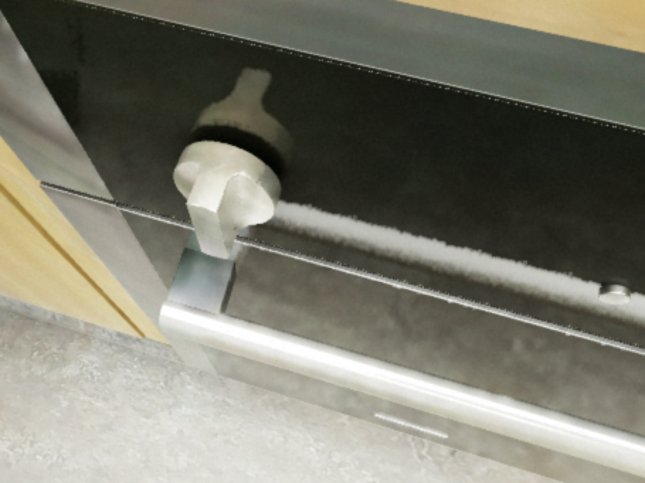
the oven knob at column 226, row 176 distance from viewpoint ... 16.6 cm
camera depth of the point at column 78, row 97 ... 17.7 cm
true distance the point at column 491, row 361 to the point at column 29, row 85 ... 27.6 cm
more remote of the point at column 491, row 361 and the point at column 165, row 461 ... The point at column 165, row 461
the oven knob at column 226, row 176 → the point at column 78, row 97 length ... 6.4 cm
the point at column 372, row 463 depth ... 77.1 cm
